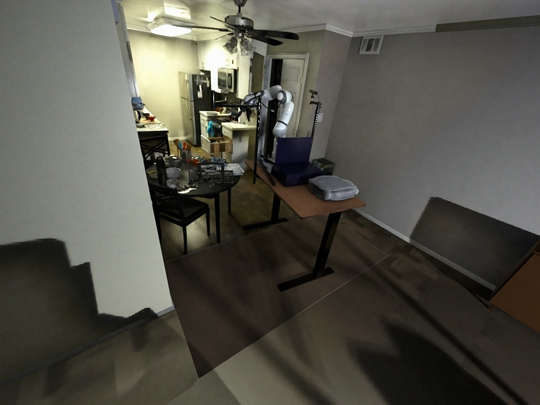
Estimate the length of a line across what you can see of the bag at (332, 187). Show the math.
Physical size ≈ 42.6 cm
Opposite edges: (309, 186), (358, 189)
Size in pixels = √((358 − 309)² + (189 − 186)²) = 49 px
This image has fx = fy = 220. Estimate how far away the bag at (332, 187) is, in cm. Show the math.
Depth = focal length × physical size / size in pixels = 220 × 42.6 / 49 = 191.3 cm
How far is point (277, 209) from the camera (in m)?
2.946
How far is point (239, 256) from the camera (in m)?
2.438
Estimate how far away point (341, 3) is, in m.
1.963
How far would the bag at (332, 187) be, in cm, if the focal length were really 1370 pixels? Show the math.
Depth = focal length × physical size / size in pixels = 1370 × 42.6 / 49 = 1191.1 cm
